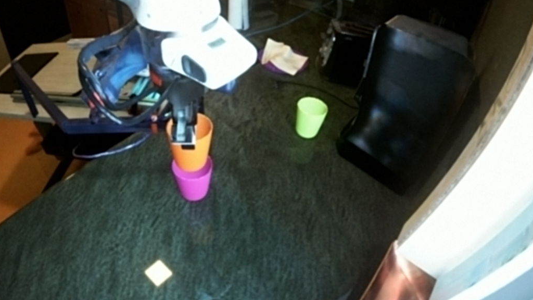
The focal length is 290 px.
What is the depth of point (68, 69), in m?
1.127
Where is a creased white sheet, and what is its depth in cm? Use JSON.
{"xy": [281, 58], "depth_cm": 97.0}
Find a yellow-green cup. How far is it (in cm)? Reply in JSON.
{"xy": [305, 115], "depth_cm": 67.1}
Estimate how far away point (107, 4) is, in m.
1.833
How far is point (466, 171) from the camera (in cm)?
28.6
